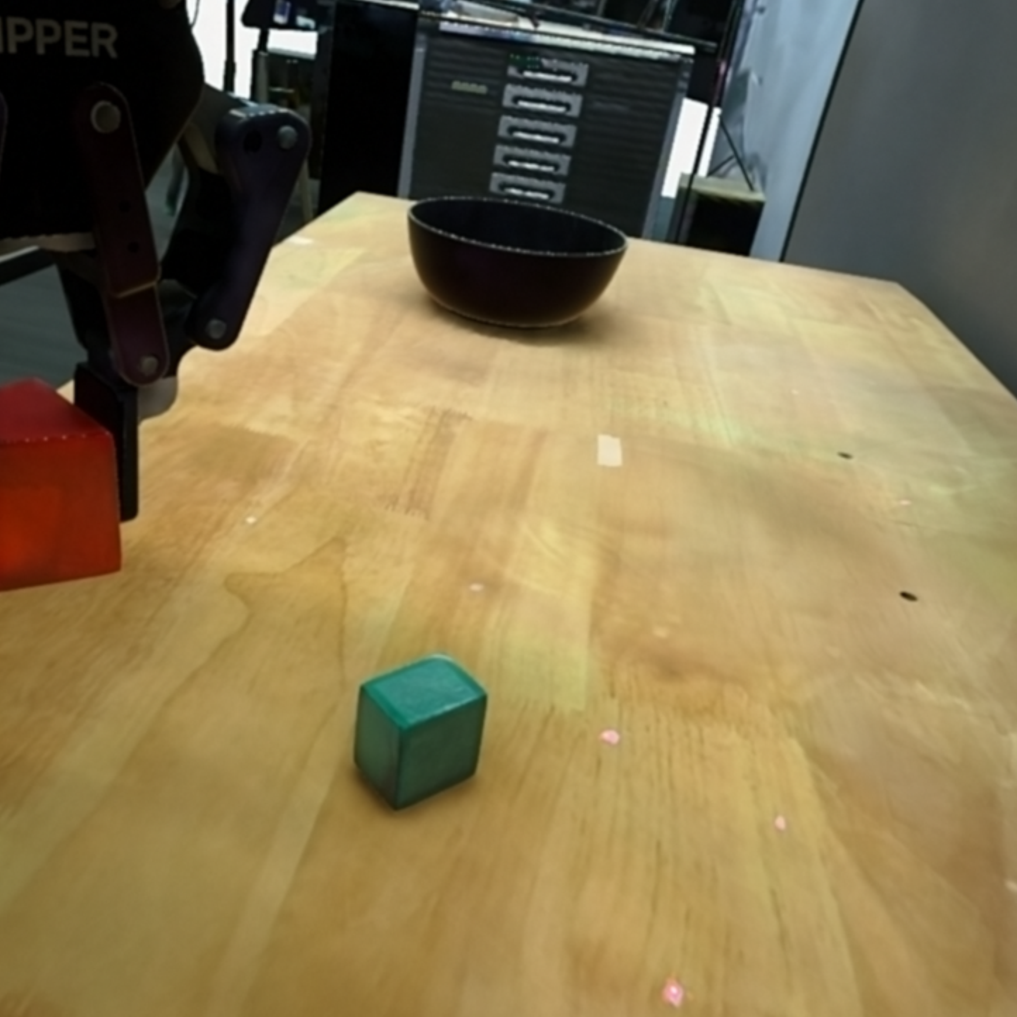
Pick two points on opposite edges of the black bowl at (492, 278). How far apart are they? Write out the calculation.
Real span ≈ 15.1 cm
Edges: (410, 248), (610, 281)
Span in pixels = sqrt((610 - 410)^2 + (281 - 248)^2) = 203 px
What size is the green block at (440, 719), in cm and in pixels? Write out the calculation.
Real span ≈ 4.8 cm
Edges: (353, 759), (487, 698)
Span in pixels = sqrt((487 - 353)^2 + (759 - 698)^2) = 147 px
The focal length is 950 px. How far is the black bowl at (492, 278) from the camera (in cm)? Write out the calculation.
Depth = focal length * real span / span in pixels = 950 * 15.1 / 203 = 70.7 cm
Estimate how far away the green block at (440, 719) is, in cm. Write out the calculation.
Depth = focal length * real span / span in pixels = 950 * 4.8 / 147 = 31.0 cm
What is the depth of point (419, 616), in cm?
38.2
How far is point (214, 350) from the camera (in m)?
0.233
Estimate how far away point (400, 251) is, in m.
0.888
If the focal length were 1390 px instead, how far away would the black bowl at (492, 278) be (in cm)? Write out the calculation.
Depth = focal length * real span / span in pixels = 1390 * 15.1 / 203 = 103.4 cm
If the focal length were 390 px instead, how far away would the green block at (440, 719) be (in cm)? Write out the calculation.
Depth = focal length * real span / span in pixels = 390 * 4.8 / 147 = 12.7 cm
